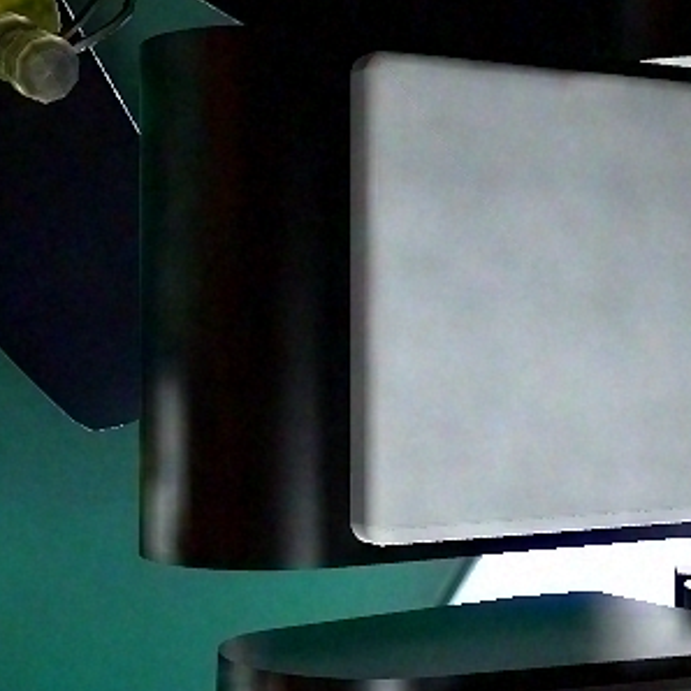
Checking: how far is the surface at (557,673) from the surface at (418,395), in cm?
1.7 cm
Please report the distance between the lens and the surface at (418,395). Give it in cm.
8.0 cm
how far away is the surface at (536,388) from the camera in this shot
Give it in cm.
8.4 cm
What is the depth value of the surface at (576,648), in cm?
8.7 cm
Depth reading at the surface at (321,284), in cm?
8.1 cm
